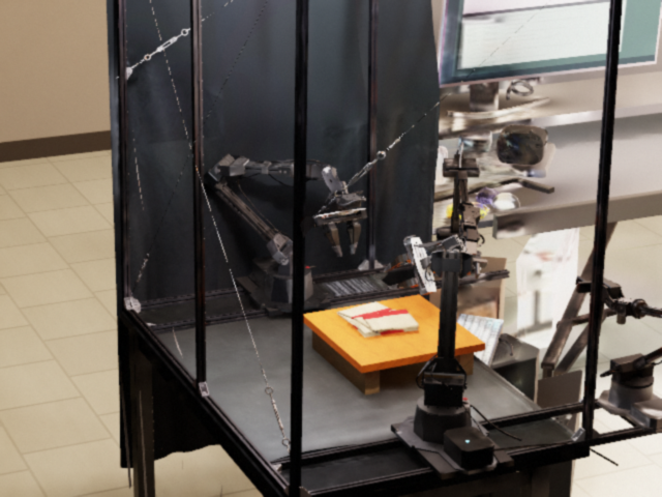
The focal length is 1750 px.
Is the point at <413, 116> nearer than 7.4 feet to the camera or not?
[a] No
[b] Yes
Answer: [a] No
Give the depth of the cloth @ <373, 325> relative to the camera.
[a] 31 feet
[b] 15 feet
[c] 66 feet
Answer: [b] 15 feet
What depth would a depth sensor at the camera report for the point at <307, 456>?
[a] 25 feet
[b] 13 feet
Answer: [b] 13 feet
How far into the scene is the point at <416, 398>, counting from the camera?
[a] 7 feet
[b] 14 feet
[c] 4 feet
Answer: [b] 14 feet
Give me the range from the camera to the point at <459, 211>.
[a] 16 feet
[b] 11 feet
Answer: [a] 16 feet
In this picture, how far from the camera is the point at <317, 48>?
[a] 35 feet
[b] 16 feet
[c] 7 feet
[d] 75 feet
Answer: [b] 16 feet
